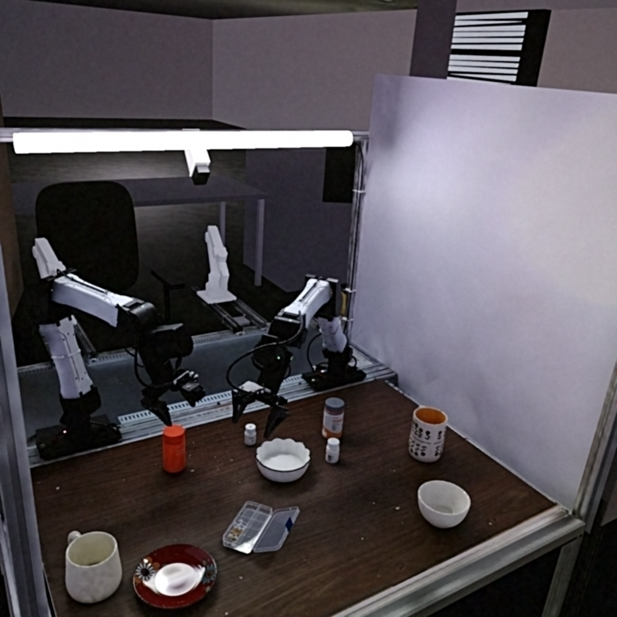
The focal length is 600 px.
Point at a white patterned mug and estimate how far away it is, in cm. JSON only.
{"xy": [424, 451], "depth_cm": 156.2}
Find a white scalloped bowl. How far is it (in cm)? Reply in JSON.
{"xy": [283, 466], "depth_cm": 151.2}
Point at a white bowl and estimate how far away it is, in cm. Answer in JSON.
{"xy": [453, 501], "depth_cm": 140.1}
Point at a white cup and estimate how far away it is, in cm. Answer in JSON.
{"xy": [85, 572], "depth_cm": 108.2}
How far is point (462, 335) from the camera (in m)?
1.753
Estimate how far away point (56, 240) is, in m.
2.827
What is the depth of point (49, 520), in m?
1.298
